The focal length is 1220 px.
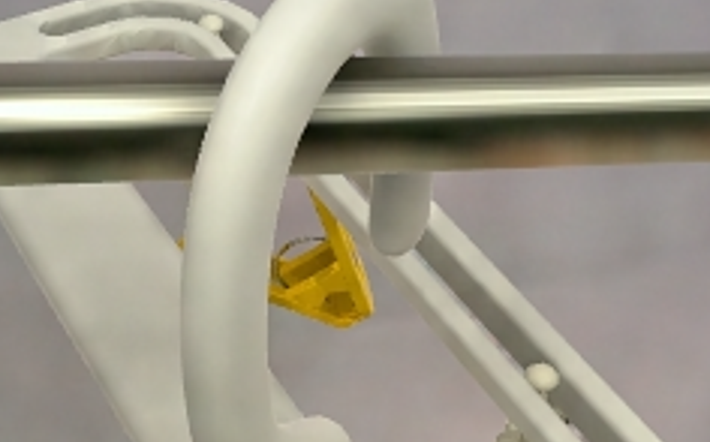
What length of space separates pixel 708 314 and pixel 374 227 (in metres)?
0.553

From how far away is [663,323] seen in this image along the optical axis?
667mm

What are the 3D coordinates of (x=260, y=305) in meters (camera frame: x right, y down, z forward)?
(-0.009, 0.008, 0.119)

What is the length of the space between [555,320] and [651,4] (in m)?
0.188

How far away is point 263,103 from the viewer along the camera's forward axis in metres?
0.108

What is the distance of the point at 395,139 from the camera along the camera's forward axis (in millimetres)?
123

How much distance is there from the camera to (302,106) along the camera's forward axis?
0.112 metres

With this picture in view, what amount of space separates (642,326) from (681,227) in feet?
0.234

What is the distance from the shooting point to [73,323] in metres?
0.222

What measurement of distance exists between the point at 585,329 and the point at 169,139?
55.6 cm

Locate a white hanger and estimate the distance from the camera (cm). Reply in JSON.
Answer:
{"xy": [160, 329], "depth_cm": 22.0}

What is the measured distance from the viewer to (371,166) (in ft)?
0.410

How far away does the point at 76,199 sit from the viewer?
0.802 ft

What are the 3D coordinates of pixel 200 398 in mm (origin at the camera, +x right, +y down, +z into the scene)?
(-15, 18, 121)

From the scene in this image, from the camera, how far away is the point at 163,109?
4.65 inches
